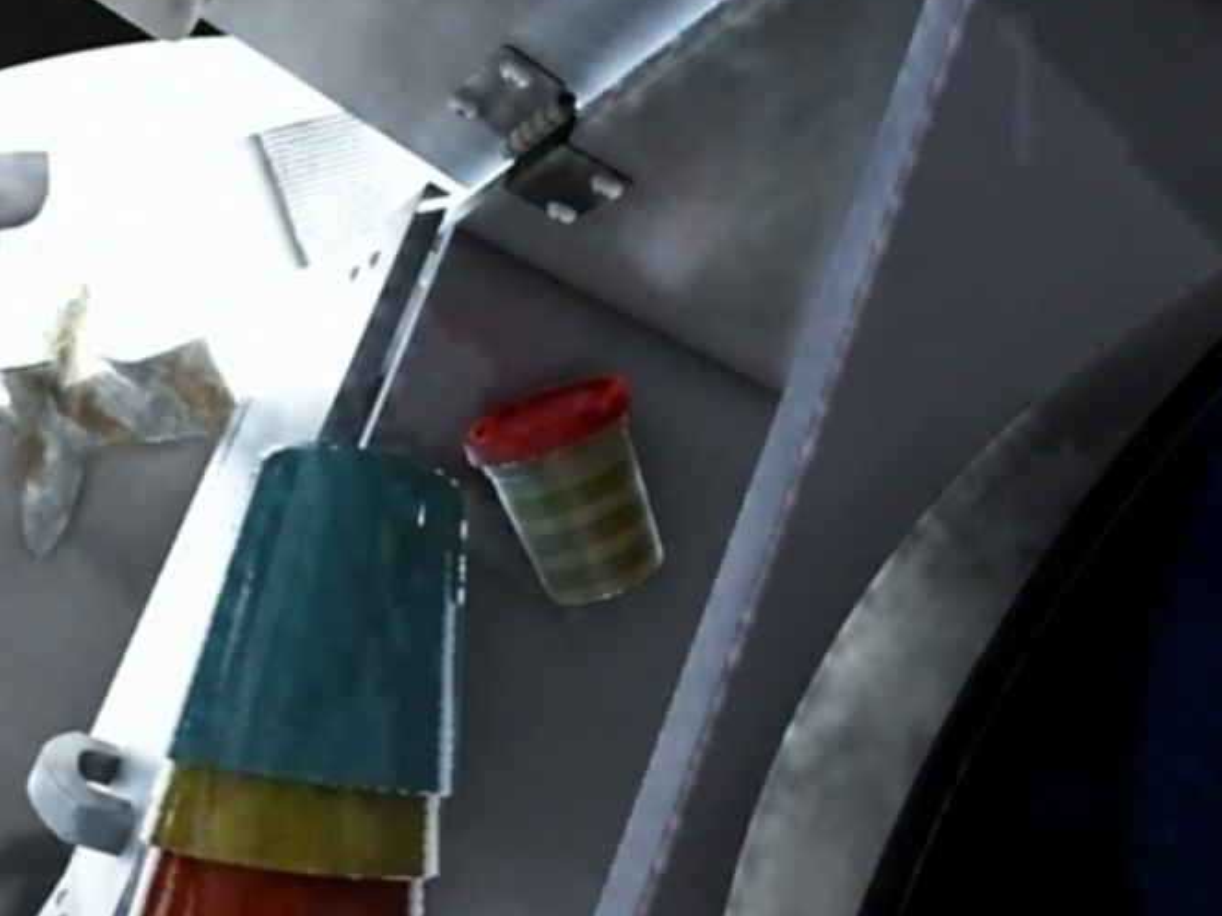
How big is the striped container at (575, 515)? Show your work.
Physical size ≈ 3.8 cm
Edges: (523, 541), (644, 493)
Size in pixels = √((644 - 523)² + (541 - 493)²) = 130 px
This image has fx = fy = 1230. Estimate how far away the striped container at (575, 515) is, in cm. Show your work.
Depth = focal length × physical size / size in pixels = 1230 × 3.8 / 130 = 36.0 cm
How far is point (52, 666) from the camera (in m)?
0.661
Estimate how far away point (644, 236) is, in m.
0.326
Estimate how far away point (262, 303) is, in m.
0.700
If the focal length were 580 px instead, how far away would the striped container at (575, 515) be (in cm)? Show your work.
Depth = focal length × physical size / size in pixels = 580 × 3.8 / 130 = 17.0 cm
